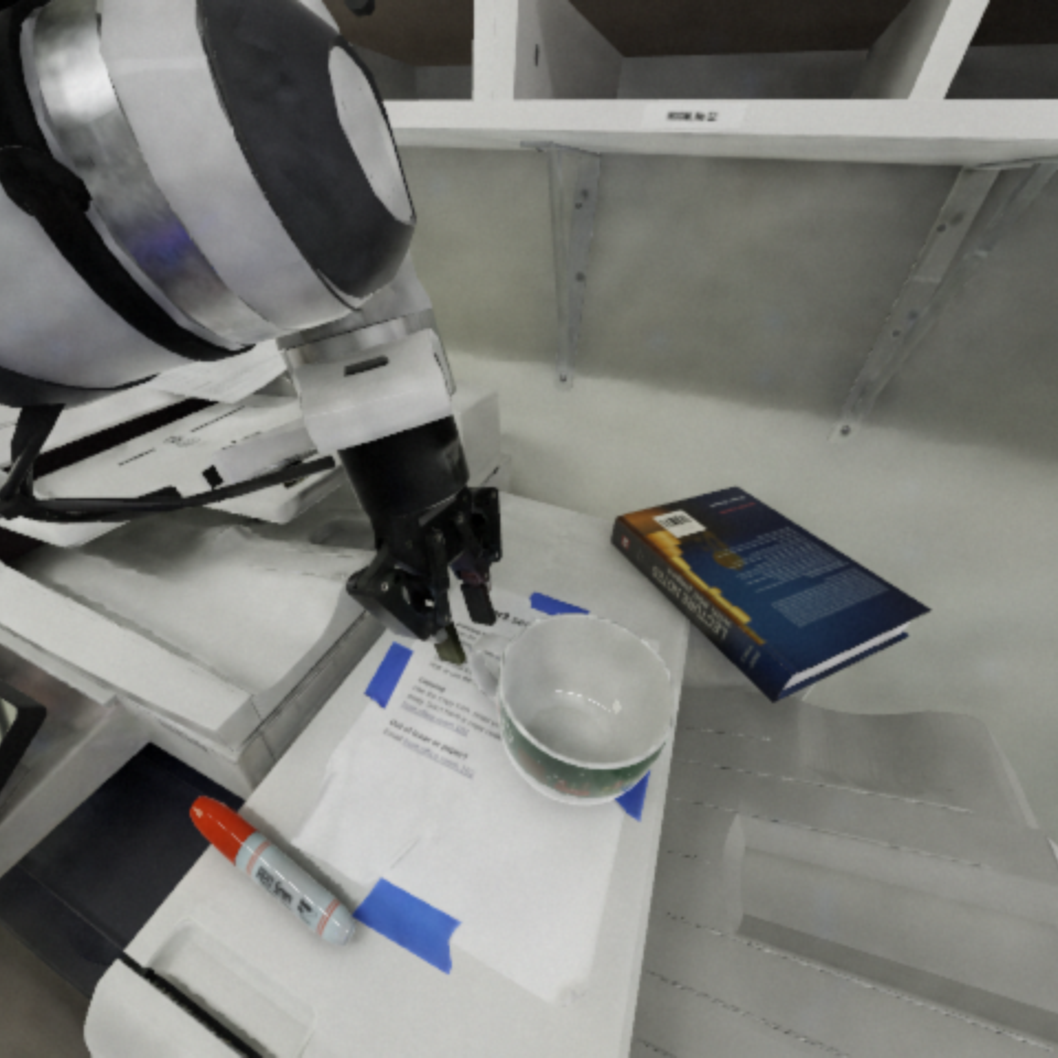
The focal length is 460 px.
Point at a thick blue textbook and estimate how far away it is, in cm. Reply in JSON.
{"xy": [706, 556], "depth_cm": 49.9}
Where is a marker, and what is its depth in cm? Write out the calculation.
Location: (270, 858)
Opposite edges: (242, 844), (350, 936)
Apparent size = √((350 − 242)² + (936 − 844)²) = 142 px
Physical size ≈ 8.8 cm
Depth = focal length × physical size ÷ apparent size = 460 × 8.8 ÷ 142 = 28.5 cm
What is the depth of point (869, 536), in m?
0.671
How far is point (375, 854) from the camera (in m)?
0.309
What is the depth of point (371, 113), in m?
0.160
